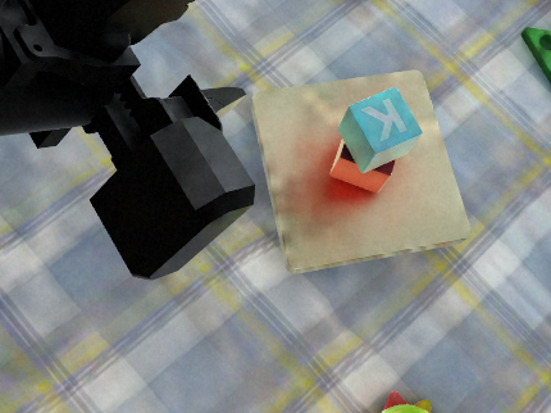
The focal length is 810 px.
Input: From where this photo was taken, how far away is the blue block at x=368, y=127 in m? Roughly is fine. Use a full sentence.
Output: In this image, the depth of the blue block at x=368, y=127 is roughly 0.41 m.
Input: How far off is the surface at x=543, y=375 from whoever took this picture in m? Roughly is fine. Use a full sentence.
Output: The range from the camera to the surface at x=543, y=375 is 0.49 m.
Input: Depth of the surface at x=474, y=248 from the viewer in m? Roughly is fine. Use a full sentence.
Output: In this image, the depth of the surface at x=474, y=248 is roughly 0.51 m.
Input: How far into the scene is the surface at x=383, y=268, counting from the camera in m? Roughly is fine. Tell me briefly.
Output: The surface at x=383, y=268 sits 0.50 m from the camera.
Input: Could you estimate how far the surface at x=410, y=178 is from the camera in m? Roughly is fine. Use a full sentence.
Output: The distance from the camera to the surface at x=410, y=178 comes out to 0.47 m.
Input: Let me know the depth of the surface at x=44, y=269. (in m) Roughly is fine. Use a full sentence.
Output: In this image, the depth of the surface at x=44, y=269 is roughly 0.48 m.
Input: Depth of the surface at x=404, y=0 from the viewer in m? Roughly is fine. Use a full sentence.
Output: The distance from the camera to the surface at x=404, y=0 comes out to 0.56 m.
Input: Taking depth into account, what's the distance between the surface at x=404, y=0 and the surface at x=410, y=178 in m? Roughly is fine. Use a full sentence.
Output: The surface at x=404, y=0 and the surface at x=410, y=178 sit about 0.16 m from each other.
